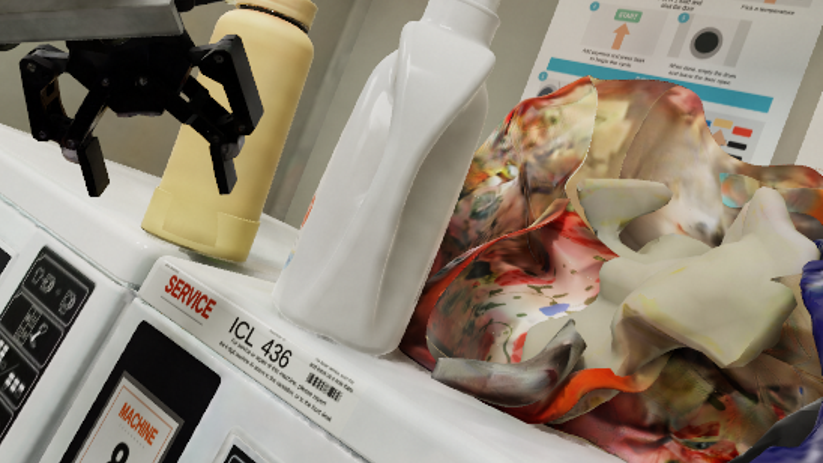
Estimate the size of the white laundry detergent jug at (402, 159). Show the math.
Real size ~ 27.3 cm
Opposite edges: (327, 336), (471, 0)
Size in pixels = sqrt((471 - 327)**2 + (336 - 0)**2) = 366 px
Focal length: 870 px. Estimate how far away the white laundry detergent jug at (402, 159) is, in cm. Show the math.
Distance = focal length * real size / size in pixels = 870 * 27.3 / 366 = 64.9 cm
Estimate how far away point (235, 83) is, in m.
0.53
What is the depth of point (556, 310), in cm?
68.2
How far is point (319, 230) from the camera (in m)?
0.62
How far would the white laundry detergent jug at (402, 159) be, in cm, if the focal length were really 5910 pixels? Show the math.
Distance = focal length * real size / size in pixels = 5910 * 27.3 / 366 = 440.8 cm
